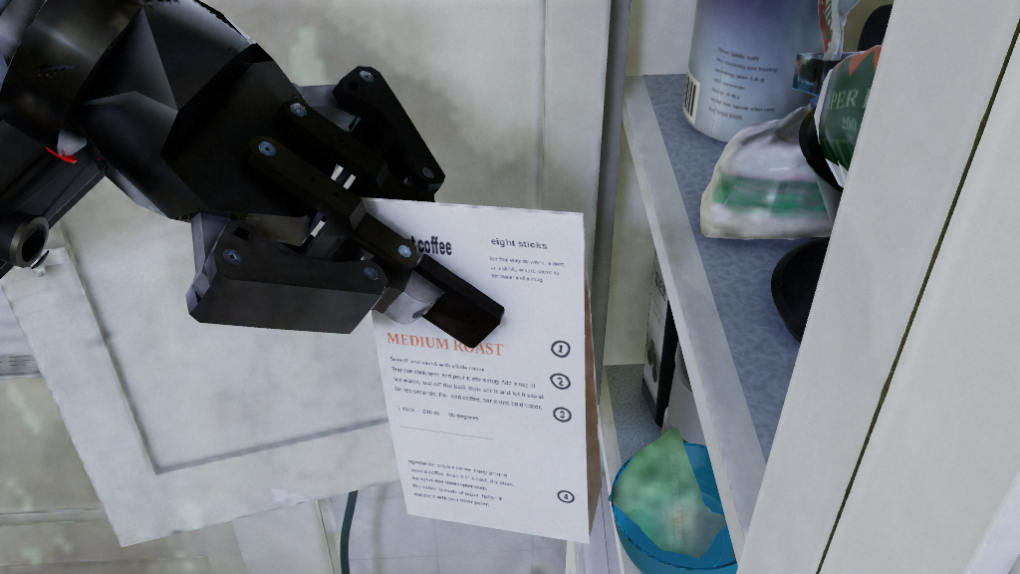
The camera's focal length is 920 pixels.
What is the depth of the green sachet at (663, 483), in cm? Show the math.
Physical size ≈ 8.8 cm
Opposite edges: (634, 455), (716, 534)
Size in pixels = √((716 - 634)² + (534 - 455)²) = 114 px
Depth = focal length × physical size / size in pixels = 920 × 8.8 / 114 = 71.0 cm
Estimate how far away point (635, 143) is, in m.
0.62
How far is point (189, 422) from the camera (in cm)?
69.6
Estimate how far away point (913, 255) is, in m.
0.18
